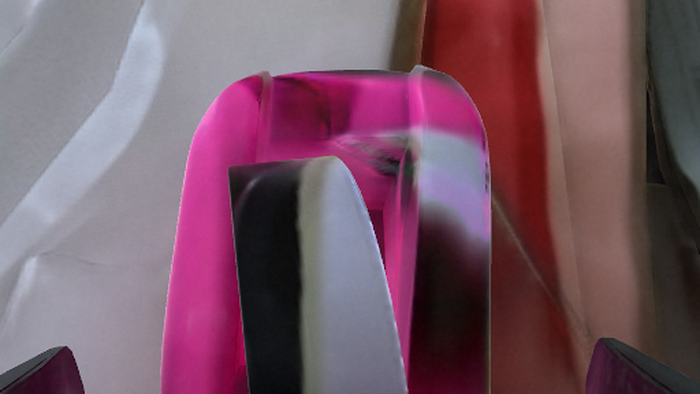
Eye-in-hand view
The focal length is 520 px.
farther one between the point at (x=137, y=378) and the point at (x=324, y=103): point at (x=137, y=378)
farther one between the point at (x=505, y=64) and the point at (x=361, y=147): point at (x=505, y=64)
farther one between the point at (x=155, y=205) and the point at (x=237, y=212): point at (x=155, y=205)
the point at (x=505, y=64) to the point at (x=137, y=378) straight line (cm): 19
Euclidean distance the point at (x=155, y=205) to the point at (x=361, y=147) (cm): 10
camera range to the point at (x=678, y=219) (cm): 21
